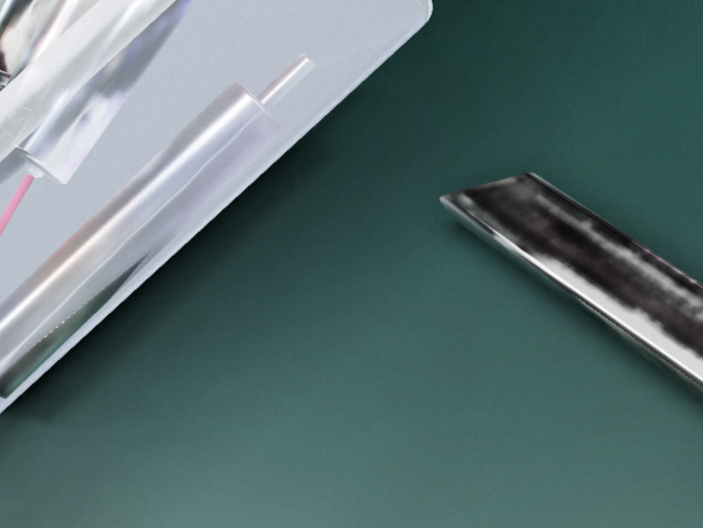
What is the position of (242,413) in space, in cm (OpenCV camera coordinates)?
(-1.6, 2.1, 26.9)

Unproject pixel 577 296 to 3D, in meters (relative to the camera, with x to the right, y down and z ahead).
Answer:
(0.029, 0.004, 0.243)

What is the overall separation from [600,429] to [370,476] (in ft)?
0.107

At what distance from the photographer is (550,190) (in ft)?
0.834

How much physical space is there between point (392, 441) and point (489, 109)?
0.055 m

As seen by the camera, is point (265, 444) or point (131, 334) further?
point (131, 334)

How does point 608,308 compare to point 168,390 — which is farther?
point 168,390

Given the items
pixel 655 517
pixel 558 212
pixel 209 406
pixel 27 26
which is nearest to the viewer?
pixel 655 517

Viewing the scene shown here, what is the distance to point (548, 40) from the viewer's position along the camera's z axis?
28.0cm

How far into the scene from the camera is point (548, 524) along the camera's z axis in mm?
234

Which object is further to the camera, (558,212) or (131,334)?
(131,334)

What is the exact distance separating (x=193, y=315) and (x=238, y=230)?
0.015 metres

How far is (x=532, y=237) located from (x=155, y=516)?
0.220ft

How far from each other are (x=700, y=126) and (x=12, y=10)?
4.99 inches

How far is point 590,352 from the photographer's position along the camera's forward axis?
245 mm

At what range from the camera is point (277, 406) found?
26.6cm

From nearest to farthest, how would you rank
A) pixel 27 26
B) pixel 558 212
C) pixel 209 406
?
pixel 558 212, pixel 209 406, pixel 27 26

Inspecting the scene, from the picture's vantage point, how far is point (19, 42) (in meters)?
0.323

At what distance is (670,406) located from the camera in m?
0.235

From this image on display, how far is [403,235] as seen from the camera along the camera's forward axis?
0.273 metres

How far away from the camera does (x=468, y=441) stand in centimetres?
24.7

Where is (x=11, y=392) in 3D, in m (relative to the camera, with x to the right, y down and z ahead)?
(-0.052, 0.020, 0.287)

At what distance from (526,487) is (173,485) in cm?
5.6
